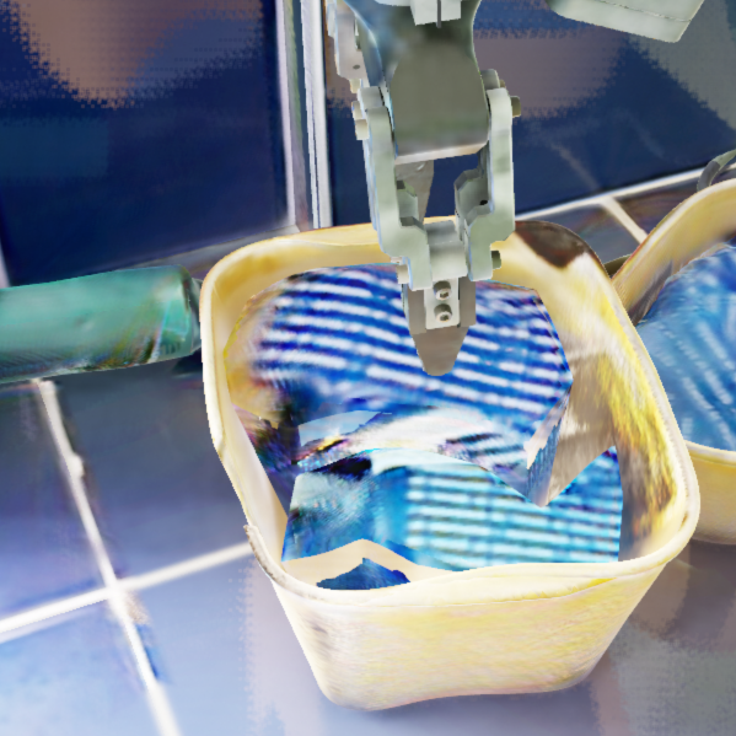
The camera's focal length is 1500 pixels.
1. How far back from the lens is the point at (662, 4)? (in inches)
15.4 in
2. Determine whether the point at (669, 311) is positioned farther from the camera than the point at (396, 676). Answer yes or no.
yes
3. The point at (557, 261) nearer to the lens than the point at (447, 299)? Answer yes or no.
no
